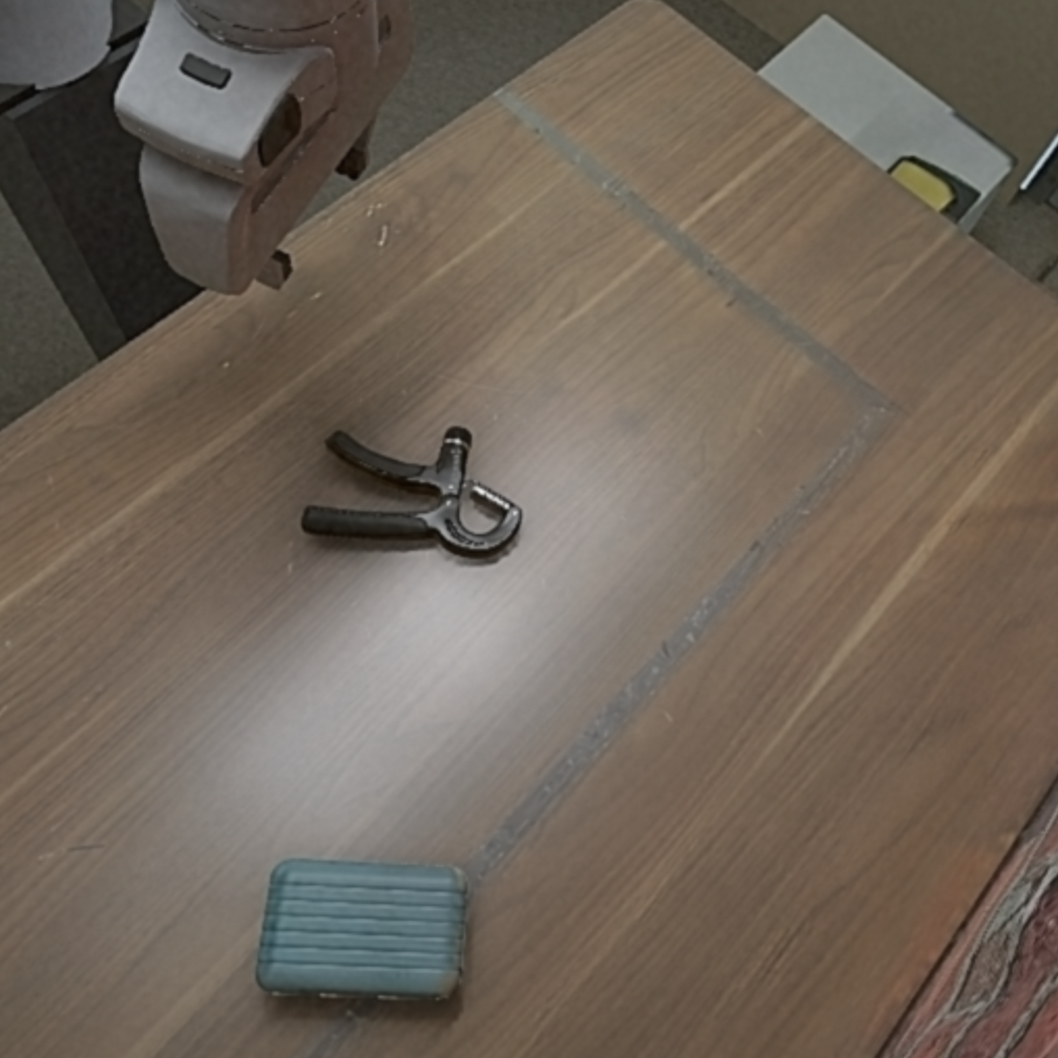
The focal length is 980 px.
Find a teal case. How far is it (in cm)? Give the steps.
Location: (368, 938)
Opposite edges: (262, 925), (465, 935)
Size in the image = sqrt((465 - 262)**2 + (935 - 925)**2) = 203 px
Physical size ~ 11.8 cm
Distance = focal length * physical size / size in the image = 980 * 11.8 / 203 = 57.0 cm
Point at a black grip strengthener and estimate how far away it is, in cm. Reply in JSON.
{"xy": [452, 462], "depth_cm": 73.3}
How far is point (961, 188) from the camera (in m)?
1.695
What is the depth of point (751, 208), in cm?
89.7
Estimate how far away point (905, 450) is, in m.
0.821
